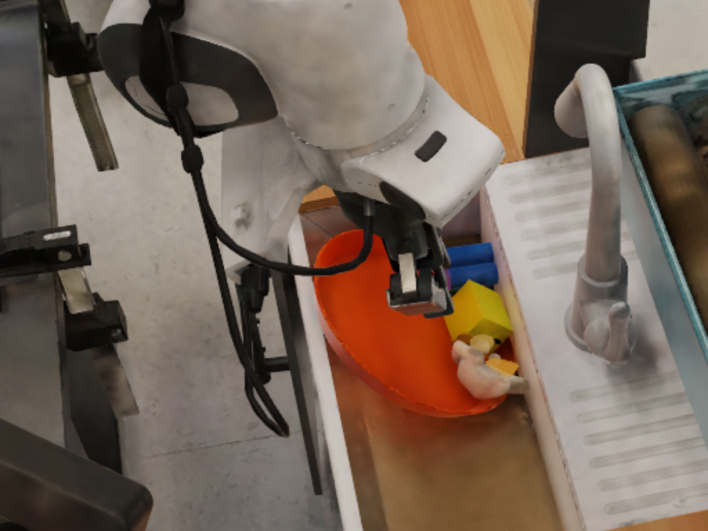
> I need to know which is nearer the camera, the gray faucet at column 591, row 108 or the pale pink toy at column 470, row 371.
1) the pale pink toy 2) the gray faucet
2) the gray faucet
> The faucet lever at column 620, row 318 further away than the point at column 506, row 429?
1) No 2) Yes
1) No
> Which sits further from the lens, the point at column 696, row 280 or the point at column 390, row 321?
1) the point at column 390, row 321 2) the point at column 696, row 280
1) the point at column 390, row 321
